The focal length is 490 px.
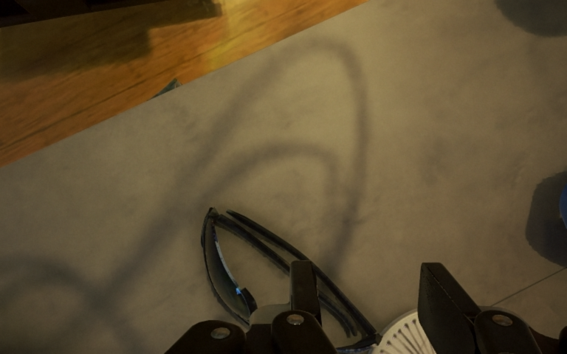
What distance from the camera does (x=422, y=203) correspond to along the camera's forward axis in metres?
0.327

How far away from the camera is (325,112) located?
322 millimetres

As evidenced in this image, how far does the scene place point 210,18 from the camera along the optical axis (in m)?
1.066

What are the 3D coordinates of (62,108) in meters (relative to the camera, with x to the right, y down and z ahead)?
(-0.473, -0.146, 1.043)

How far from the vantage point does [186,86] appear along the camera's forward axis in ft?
1.036

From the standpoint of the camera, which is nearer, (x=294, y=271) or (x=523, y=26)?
(x=294, y=271)

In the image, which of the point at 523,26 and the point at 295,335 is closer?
the point at 295,335

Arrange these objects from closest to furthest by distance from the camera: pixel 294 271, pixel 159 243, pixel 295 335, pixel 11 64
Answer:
pixel 295 335, pixel 294 271, pixel 159 243, pixel 11 64

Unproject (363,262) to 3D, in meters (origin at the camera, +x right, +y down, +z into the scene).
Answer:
(0.053, 0.057, 0.324)

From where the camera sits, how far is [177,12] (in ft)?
3.482

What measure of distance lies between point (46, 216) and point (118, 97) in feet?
2.608

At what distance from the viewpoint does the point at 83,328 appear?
31.1cm

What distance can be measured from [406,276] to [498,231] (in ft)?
0.231

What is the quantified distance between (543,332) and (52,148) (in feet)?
1.141

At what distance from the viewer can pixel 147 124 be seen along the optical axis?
31.4 cm

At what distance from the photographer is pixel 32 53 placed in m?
1.038

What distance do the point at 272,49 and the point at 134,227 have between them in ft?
0.480
